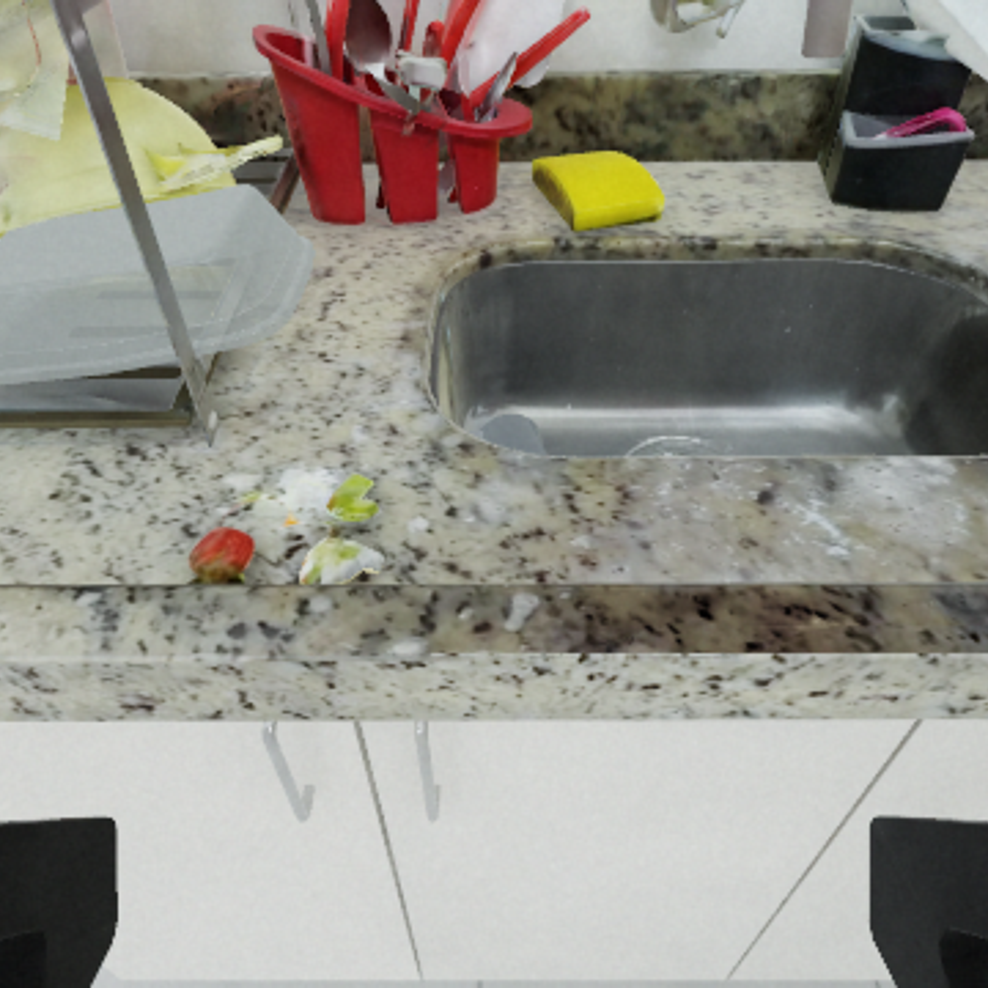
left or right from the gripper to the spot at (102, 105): left
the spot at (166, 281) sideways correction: 170mm left
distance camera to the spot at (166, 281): 402mm
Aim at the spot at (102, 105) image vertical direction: up
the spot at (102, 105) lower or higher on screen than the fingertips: higher
